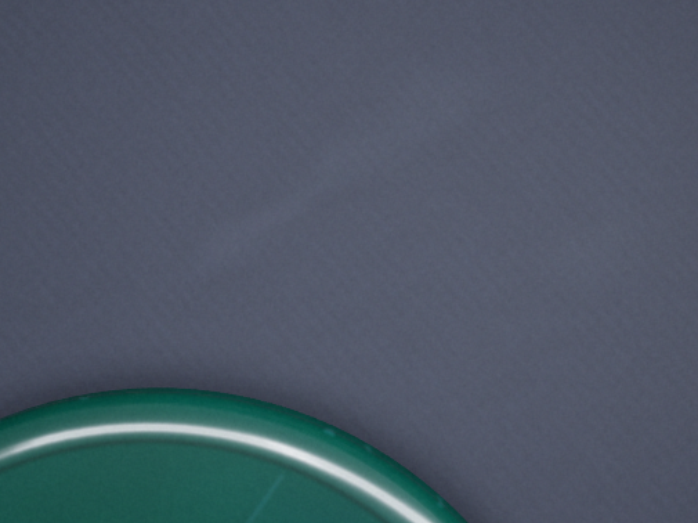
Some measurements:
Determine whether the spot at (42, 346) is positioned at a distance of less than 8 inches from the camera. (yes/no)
Yes

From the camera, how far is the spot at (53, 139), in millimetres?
136 millimetres

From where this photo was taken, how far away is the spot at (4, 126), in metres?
0.136 metres

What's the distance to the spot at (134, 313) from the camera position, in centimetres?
13.3 centimetres

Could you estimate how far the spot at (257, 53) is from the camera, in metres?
0.138 metres

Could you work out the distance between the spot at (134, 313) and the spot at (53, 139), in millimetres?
21 millimetres

